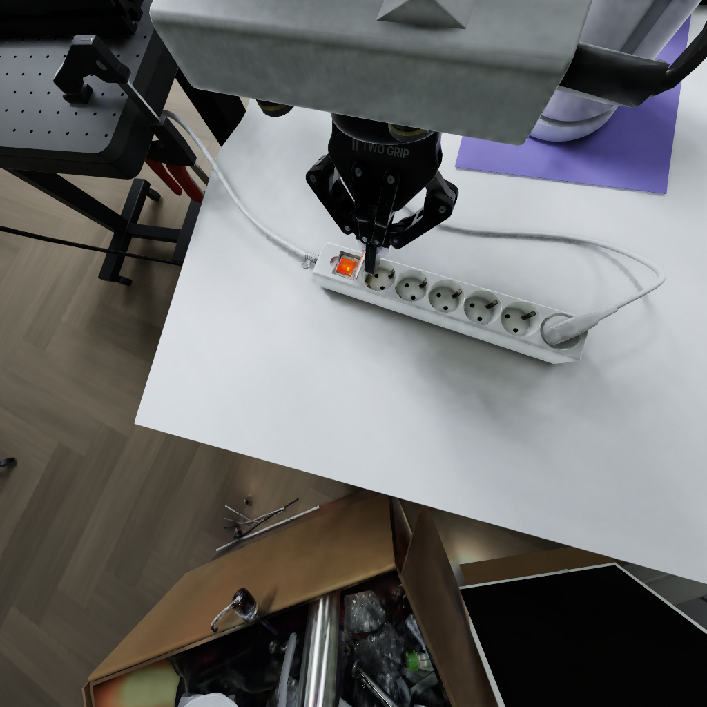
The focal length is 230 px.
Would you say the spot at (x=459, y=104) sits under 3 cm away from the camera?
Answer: nope
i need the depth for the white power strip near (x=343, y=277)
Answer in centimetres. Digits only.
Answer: 29.3
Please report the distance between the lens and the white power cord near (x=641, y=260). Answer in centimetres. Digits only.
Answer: 25.8
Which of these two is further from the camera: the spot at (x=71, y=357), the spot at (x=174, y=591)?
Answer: spot at (x=71, y=357)
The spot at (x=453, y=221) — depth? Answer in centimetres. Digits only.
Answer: 32.3
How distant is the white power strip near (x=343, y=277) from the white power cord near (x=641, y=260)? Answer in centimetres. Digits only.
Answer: 34.1
